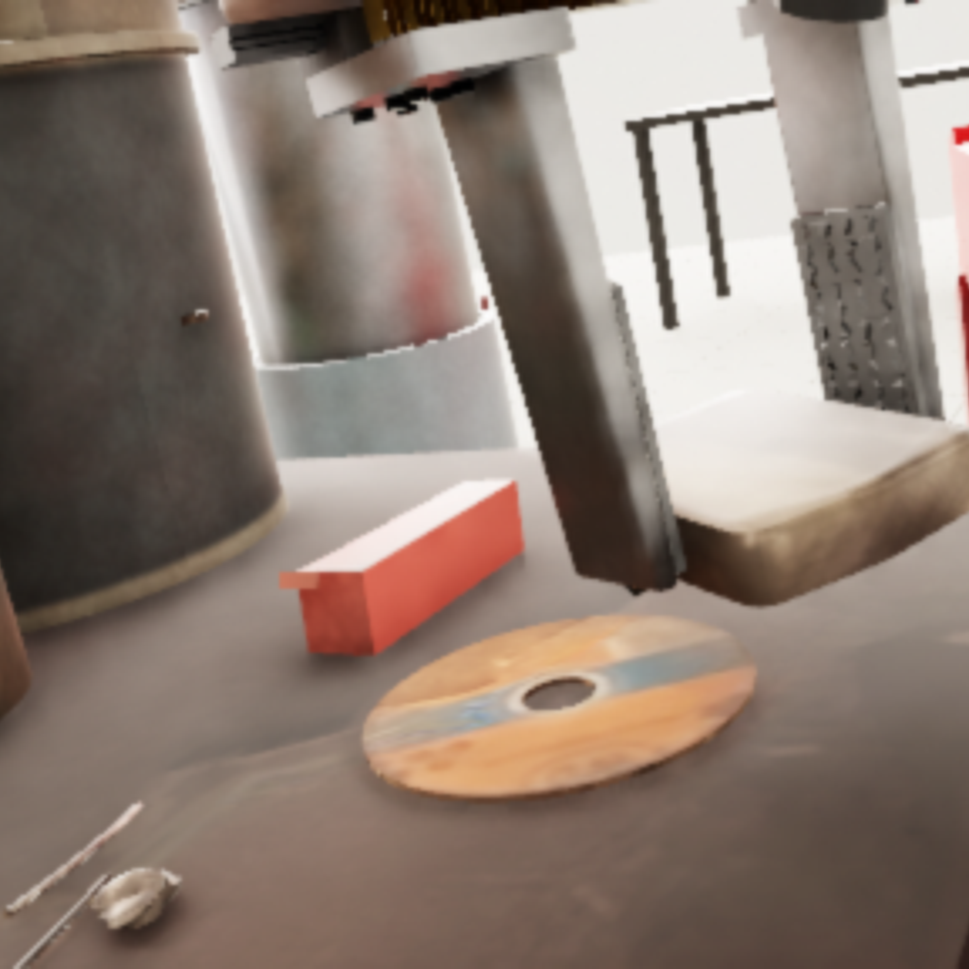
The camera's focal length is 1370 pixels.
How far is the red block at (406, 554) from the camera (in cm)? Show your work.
Physical span ≈ 3.0 cm
Endpoints: (390, 521), (435, 612)
Apparent span = √((435 − 390)² + (612 − 521)²) = 102 px
Depth = focal length × physical span / apparent span = 1370 × 3.0 / 102 = 40.3 cm
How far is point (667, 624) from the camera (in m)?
0.35
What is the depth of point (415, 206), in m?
0.89
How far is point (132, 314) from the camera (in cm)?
43.0
